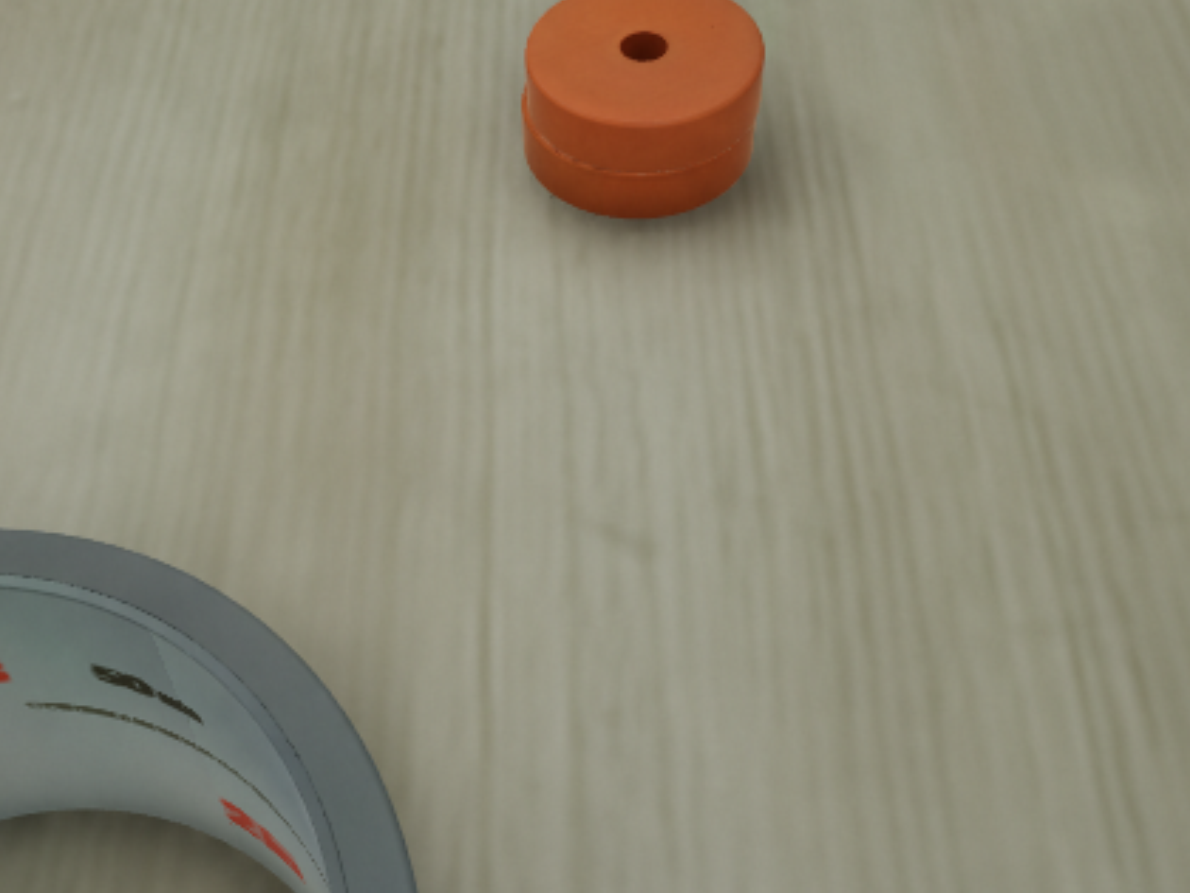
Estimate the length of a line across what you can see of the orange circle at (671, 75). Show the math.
Actual size ~ 3.5 cm
Opposite edges: (524, 75), (761, 75)
Size in the image = 761 - 524 = 237 px
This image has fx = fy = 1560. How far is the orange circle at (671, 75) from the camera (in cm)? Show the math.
Distance = focal length * actual size / size in the image = 1560 * 3.5 / 237 = 23.0 cm
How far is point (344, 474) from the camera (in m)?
0.215
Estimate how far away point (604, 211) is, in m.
0.241
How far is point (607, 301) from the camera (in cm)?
23.1
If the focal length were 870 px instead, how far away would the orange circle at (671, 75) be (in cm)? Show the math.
Distance = focal length * actual size / size in the image = 870 * 3.5 / 237 = 12.8 cm
